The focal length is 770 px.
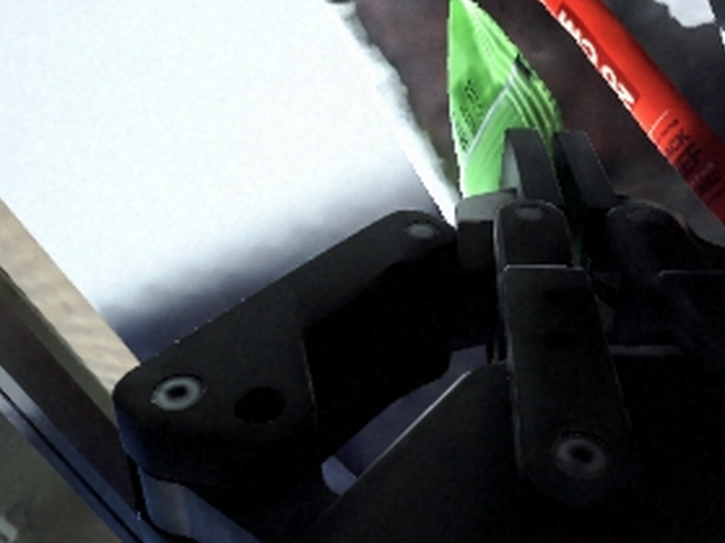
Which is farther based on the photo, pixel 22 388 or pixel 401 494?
pixel 22 388

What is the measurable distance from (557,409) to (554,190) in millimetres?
65

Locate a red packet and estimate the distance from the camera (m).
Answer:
(705, 172), 0.253 m

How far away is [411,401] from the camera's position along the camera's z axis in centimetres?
56.6

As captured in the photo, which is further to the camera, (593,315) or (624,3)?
(624,3)

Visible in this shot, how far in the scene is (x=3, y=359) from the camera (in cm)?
80.9

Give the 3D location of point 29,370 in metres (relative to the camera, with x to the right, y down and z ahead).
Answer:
(-0.338, 0.101, 0.823)

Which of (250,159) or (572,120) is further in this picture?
(250,159)

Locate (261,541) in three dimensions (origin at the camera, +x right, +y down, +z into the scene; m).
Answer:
(-0.010, 0.028, 0.083)

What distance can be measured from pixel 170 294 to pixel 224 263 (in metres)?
0.09

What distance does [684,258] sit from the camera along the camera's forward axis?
0.11 meters

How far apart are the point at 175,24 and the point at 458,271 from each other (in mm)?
397

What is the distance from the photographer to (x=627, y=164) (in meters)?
0.34

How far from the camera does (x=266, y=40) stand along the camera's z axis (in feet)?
1.43

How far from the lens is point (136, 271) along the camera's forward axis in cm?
66.7

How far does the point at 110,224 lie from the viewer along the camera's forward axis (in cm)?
64.4

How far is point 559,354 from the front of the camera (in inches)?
3.46

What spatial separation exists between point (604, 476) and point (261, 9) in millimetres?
395
